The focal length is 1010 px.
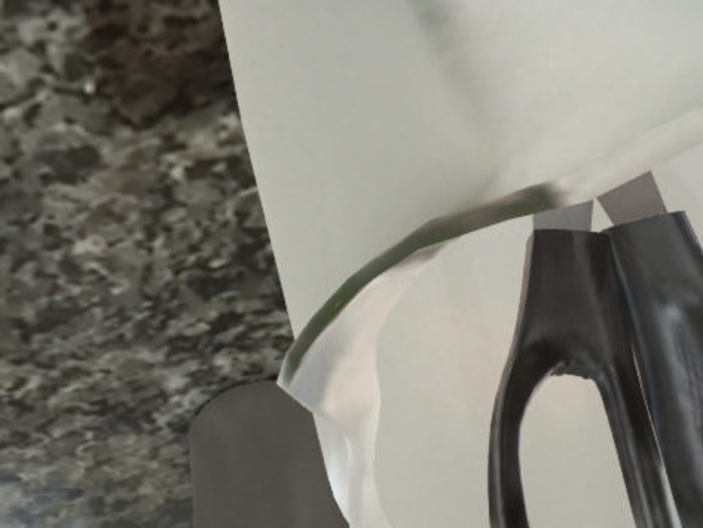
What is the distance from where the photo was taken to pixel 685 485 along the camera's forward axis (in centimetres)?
17.1

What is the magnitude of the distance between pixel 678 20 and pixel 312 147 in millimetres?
56

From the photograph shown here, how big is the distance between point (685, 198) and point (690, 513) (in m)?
0.095

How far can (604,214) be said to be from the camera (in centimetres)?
25.4

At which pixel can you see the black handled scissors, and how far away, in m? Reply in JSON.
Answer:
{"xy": [613, 284], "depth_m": 0.184}

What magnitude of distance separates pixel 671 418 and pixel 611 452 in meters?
0.040

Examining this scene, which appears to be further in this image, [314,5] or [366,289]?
[314,5]

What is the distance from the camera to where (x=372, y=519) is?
5.69 inches

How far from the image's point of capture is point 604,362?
0.587 feet

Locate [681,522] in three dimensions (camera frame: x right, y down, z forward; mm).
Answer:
(56, 44, 170)

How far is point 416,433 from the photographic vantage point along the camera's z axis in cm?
20.0

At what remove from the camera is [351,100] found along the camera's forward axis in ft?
0.461

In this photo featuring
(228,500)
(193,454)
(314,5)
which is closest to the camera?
(314,5)

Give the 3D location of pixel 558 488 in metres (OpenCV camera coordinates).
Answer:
(0.042, 0.046, 0.205)

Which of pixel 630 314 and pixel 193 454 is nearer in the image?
pixel 630 314

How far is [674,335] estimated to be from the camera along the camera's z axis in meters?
0.181

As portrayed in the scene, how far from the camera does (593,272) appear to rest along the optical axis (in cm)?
18.5

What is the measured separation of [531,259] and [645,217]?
0.024 m
